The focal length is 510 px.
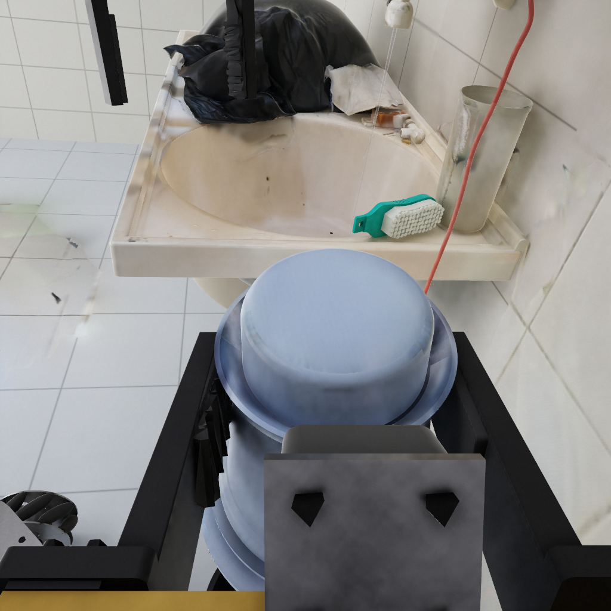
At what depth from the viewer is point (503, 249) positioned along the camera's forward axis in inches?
26.36

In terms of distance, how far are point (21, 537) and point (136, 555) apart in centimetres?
106.3

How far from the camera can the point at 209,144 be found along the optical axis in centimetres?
96.6

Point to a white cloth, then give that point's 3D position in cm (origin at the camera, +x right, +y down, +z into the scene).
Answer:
[361, 96], at (11.3, -42.2, 102.7)

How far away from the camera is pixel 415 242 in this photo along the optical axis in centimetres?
68.7

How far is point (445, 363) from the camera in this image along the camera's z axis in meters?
0.143

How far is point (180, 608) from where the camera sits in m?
0.084

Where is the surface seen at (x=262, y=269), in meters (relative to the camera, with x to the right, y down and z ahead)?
(-0.053, -0.045, 0.635)

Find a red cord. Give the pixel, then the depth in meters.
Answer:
(462,194), 0.497 meters

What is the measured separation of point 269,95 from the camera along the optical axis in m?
0.983

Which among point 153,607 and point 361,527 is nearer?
point 361,527

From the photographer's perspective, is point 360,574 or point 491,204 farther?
point 491,204

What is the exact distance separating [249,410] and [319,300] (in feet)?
0.113

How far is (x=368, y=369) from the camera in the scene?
121 mm

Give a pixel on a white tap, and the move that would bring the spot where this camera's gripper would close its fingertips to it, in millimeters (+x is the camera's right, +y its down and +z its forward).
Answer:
(394, 17), offset (115, -421, 536)

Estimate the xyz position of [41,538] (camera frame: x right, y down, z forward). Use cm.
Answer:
(-58.9, 52.0, 113.7)

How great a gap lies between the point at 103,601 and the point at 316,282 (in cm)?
8.8

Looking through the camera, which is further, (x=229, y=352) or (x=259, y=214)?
(x=259, y=214)

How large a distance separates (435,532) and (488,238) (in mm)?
704

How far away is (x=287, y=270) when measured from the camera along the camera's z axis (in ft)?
0.477
